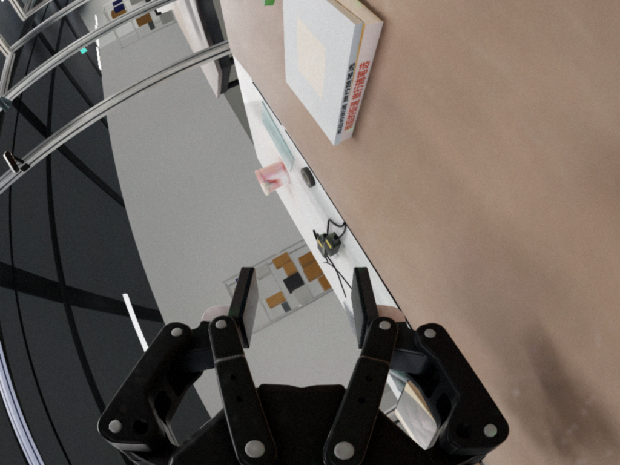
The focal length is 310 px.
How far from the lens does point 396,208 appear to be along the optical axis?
0.47 m

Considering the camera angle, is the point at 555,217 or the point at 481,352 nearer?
the point at 555,217

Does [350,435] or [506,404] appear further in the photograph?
[506,404]

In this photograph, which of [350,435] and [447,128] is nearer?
[350,435]

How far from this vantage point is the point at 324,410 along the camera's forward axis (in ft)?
0.29

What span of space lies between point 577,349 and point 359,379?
0.937 ft

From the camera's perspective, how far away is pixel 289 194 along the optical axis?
129.2 centimetres

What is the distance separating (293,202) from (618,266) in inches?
47.23

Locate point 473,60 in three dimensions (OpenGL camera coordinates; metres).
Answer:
(0.133, 0.140, -0.200)

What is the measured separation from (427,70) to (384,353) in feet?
0.87

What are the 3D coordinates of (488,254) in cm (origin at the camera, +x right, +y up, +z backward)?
(20.0, -2.5, -30.6)

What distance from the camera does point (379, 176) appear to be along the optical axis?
467 mm

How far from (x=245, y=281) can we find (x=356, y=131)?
0.38 meters

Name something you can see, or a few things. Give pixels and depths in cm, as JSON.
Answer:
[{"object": "pale teal rectangular sheet", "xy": [275, 136], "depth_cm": 98.3}, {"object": "book", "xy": [332, 28], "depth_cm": 29.6}]

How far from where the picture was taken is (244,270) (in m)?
0.15

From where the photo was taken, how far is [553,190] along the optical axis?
189mm

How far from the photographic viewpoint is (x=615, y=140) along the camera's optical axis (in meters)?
0.12

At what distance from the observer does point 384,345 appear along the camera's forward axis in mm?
109
